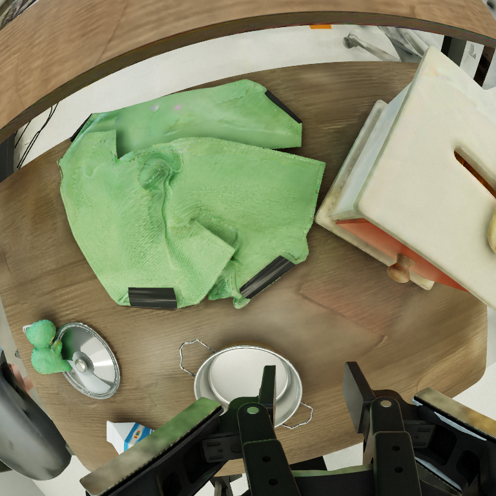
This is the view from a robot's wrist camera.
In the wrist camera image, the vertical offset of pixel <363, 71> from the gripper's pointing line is 262 mm up.
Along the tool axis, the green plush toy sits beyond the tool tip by 52 mm.
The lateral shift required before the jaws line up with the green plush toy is 277 mm left.
